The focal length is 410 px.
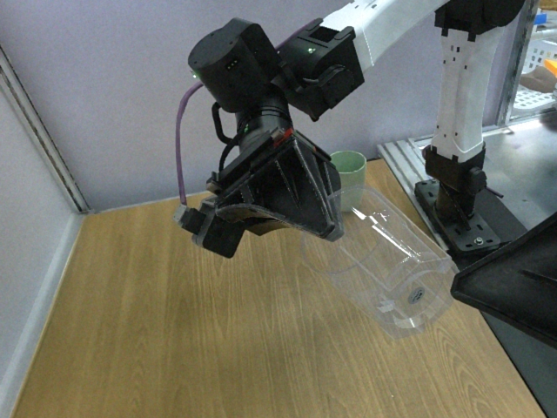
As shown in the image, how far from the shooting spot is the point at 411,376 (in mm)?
556

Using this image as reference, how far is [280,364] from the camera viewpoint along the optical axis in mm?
596

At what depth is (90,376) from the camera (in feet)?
2.05

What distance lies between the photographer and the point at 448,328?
1.977ft

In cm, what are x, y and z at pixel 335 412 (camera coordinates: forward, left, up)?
(53.4, -7.4, -26.4)

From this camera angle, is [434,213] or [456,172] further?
[434,213]

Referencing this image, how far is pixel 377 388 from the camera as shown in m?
0.55

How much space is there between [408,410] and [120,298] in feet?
1.67

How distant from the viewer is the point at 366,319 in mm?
634

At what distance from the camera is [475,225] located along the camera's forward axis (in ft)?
2.34

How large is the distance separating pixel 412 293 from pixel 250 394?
385 millimetres

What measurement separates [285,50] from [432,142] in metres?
0.33

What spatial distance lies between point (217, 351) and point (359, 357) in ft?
0.70

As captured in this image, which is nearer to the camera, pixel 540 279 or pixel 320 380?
pixel 540 279

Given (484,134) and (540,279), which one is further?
(484,134)

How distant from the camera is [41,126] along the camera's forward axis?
0.85 metres

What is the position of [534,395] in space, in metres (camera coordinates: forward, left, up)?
(0.515, -0.321, -0.234)

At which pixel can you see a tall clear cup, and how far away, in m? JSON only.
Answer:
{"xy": [386, 281], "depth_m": 0.249}
